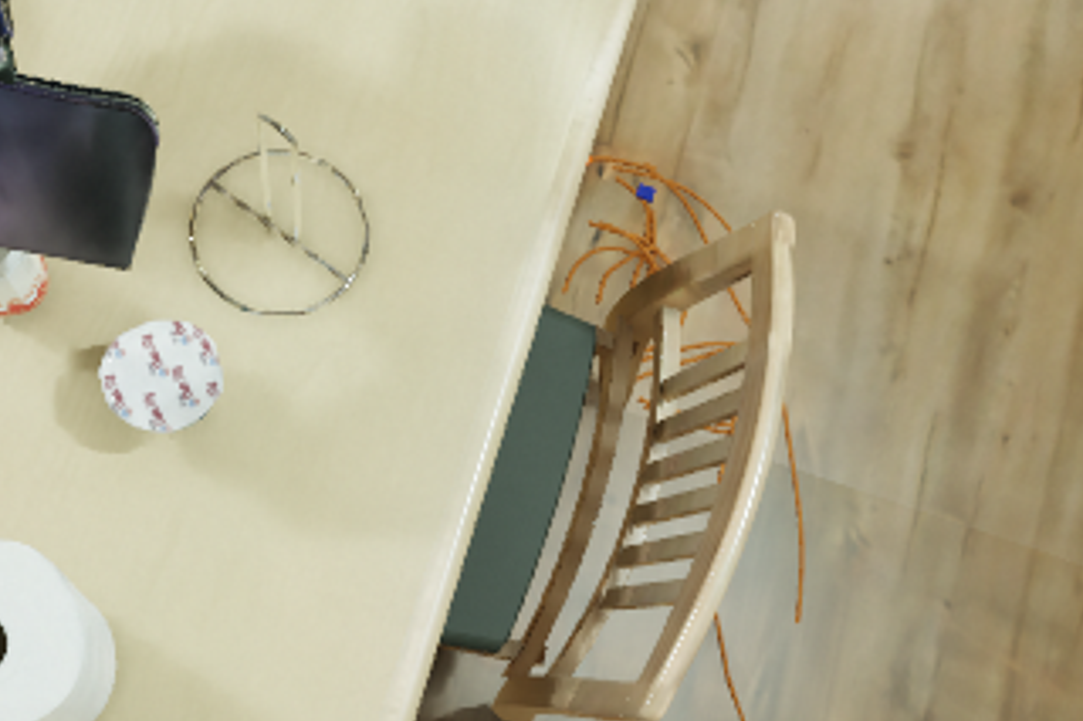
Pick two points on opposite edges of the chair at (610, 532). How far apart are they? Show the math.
Real size ~ 47.5 cm
Opposite edges: (555, 713), (699, 247)
Size in pixels = sqrt((699 - 555)**2 + (713 - 247)**2) = 488 px
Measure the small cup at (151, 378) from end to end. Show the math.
Real size ~ 9.3 cm
Opposite edges: (104, 390), (219, 362)
Size in pixels = sqrt((219 - 104)**2 + (390 - 362)**2) = 118 px
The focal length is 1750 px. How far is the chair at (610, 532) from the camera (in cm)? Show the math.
Distance from the camera = focal length * real size / size in pixels = 1750 * 47.5 / 488 = 170.3 cm
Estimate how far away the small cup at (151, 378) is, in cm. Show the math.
Distance from the camera = focal length * real size / size in pixels = 1750 * 9.3 / 118 = 137.9 cm
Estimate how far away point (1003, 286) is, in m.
2.581
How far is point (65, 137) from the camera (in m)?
1.175
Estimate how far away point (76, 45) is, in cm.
158.4
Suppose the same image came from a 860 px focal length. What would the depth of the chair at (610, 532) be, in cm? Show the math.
Distance from the camera = focal length * real size / size in pixels = 860 * 47.5 / 488 = 83.7 cm
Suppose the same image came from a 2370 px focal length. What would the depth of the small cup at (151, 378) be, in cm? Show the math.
Distance from the camera = focal length * real size / size in pixels = 2370 * 9.3 / 118 = 186.8 cm
